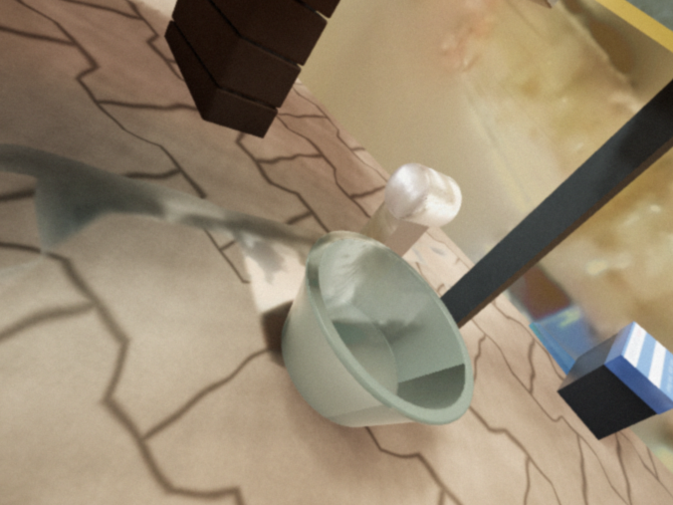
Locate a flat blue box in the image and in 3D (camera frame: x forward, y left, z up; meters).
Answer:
(562, 355), at (0.867, -0.491, -0.223)

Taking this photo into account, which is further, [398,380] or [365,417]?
[398,380]

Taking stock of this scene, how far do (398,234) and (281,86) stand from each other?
296mm

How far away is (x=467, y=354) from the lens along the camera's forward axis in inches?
16.52

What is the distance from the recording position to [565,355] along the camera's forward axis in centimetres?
87.9

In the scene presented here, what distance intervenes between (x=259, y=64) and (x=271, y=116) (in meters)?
0.091

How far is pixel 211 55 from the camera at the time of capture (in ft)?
1.844

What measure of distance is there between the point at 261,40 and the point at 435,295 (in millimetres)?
411

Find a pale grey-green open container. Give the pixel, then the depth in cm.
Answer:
(384,338), 47.3 cm

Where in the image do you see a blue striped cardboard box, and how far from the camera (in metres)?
(640, 350), 0.713 metres

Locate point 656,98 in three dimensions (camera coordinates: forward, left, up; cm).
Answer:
(40.9, -33.0, 15.9)

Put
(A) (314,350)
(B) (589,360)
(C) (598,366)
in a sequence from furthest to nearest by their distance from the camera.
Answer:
(B) (589,360) > (C) (598,366) > (A) (314,350)

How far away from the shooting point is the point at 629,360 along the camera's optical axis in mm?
663

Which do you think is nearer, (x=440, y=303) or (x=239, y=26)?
(x=440, y=303)

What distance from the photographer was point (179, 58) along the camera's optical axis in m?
0.629

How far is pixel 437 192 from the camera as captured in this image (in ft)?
1.555

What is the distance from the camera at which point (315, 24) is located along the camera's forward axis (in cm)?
55.5

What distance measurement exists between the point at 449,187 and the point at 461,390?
0.245 m

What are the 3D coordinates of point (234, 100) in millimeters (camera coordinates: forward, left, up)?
(578, 152, 227)

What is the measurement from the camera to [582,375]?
0.730 metres

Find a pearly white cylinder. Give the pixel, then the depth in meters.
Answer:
(432, 197), 0.469 meters
